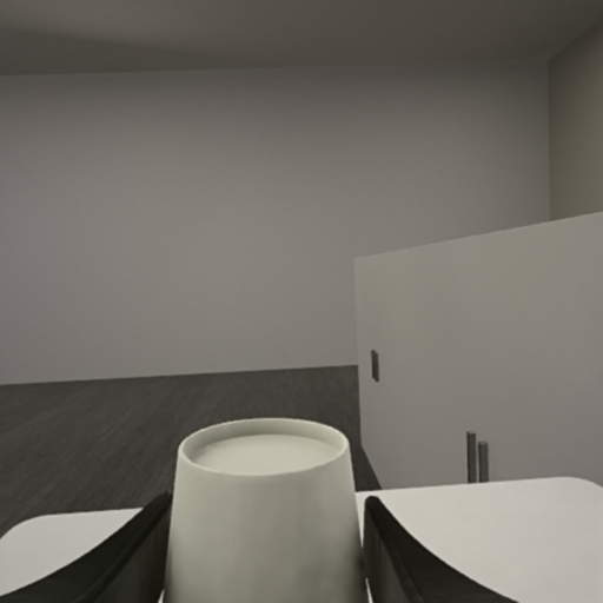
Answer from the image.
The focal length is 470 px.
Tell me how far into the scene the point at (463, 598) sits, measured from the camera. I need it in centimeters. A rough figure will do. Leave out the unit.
10
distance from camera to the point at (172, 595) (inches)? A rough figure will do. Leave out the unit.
5
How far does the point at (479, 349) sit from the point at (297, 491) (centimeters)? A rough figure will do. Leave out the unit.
93
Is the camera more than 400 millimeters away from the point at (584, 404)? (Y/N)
Y.
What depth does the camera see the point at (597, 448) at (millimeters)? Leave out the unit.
614
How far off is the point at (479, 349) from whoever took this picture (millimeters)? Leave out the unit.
970
